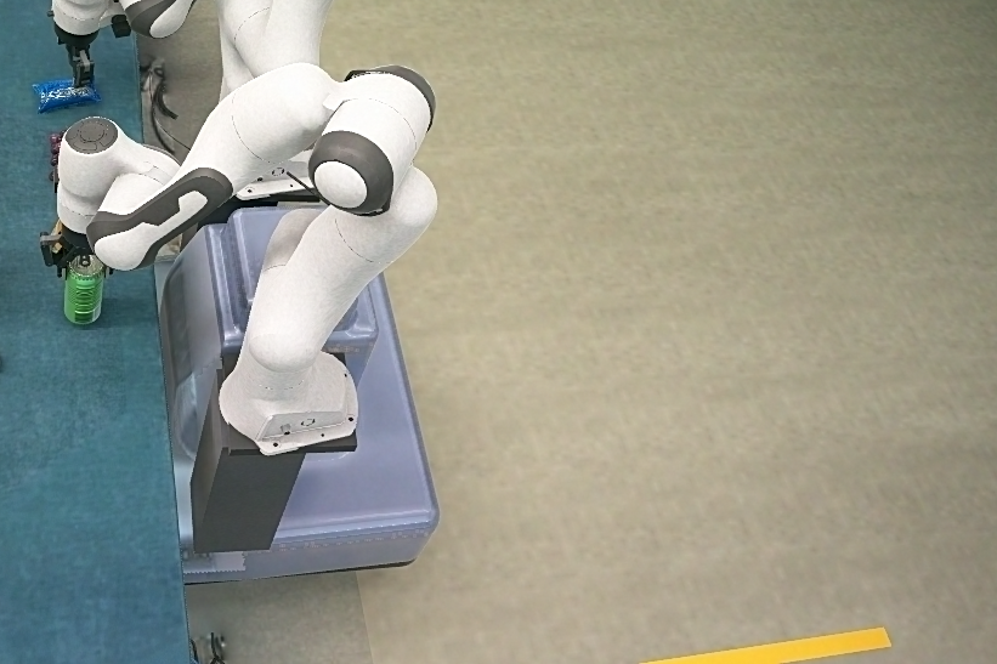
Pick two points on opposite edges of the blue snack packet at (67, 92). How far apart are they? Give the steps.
True span: about 10.3 cm
Edges: (41, 98), (94, 88)
Span in pixels = sqrt((94 - 41)^2 + (98 - 88)^2) = 54 px
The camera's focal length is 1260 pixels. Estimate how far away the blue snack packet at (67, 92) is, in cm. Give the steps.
Depth = focal length * true span / span in pixels = 1260 * 10.3 / 54 = 240.3 cm
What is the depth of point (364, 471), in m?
2.50
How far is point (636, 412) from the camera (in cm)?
309.8
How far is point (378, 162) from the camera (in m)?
1.46
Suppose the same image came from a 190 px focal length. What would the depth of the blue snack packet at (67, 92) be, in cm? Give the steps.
Depth = focal length * true span / span in pixels = 190 * 10.3 / 54 = 36.2 cm
